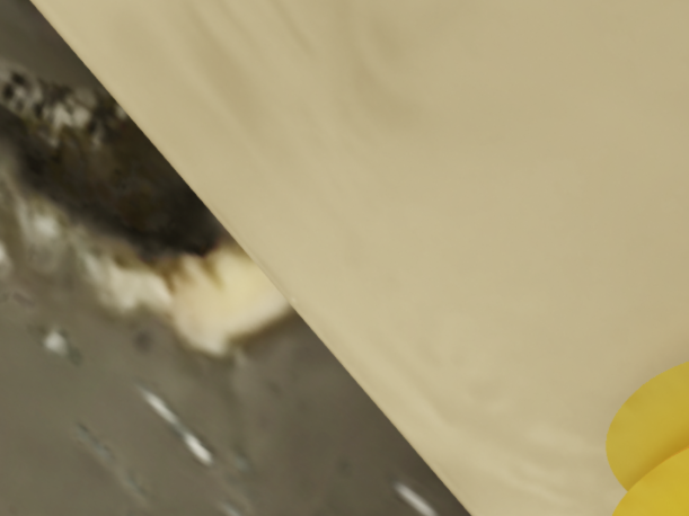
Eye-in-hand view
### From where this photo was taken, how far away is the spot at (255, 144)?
22.4 cm

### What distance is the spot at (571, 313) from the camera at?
22.1 cm

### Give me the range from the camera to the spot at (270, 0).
21.1 cm

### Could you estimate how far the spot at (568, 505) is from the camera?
23.9 cm

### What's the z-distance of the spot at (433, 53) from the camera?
20.7 cm

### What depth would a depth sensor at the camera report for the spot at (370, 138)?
21.7 cm

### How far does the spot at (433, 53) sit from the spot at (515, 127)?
1.7 cm

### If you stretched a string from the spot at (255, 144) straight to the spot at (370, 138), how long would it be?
2.0 cm

